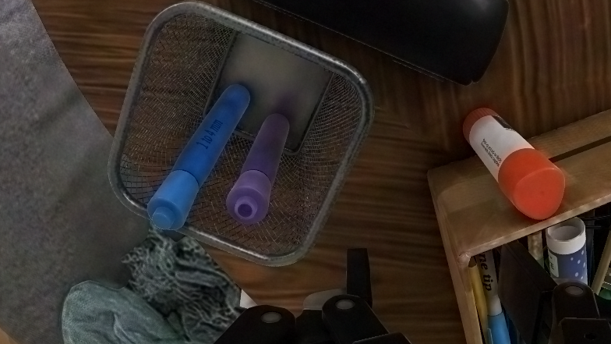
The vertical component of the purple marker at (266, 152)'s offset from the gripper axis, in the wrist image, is 1 inch up.
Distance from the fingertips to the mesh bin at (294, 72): 7 inches.
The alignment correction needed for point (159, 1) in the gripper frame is 6 inches left and 4 inches up.
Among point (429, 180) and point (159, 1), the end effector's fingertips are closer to point (429, 180).
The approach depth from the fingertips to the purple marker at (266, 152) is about 3 inches.
